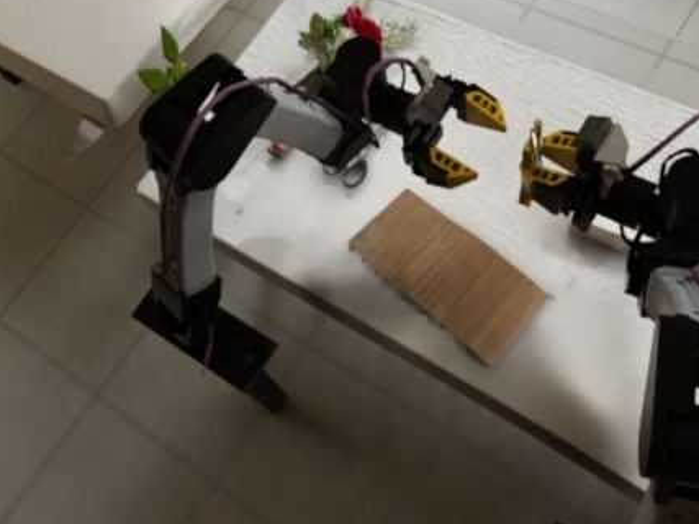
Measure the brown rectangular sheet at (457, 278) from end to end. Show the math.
Actual size ≈ 25.8 cm
Opposite edges: (379, 212), (520, 331)
Size in pixels = √((520 - 379)² + (331 - 212)²) = 185 px
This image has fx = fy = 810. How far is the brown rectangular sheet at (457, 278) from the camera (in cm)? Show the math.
Distance = focal length × actual size / size in pixels = 810 × 25.8 / 185 = 113.0 cm
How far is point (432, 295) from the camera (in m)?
1.103
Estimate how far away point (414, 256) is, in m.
1.136
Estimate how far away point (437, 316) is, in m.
1.092
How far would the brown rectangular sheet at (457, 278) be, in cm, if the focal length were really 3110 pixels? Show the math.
Distance = focal length × actual size / size in pixels = 3110 × 25.8 / 185 = 433.7 cm
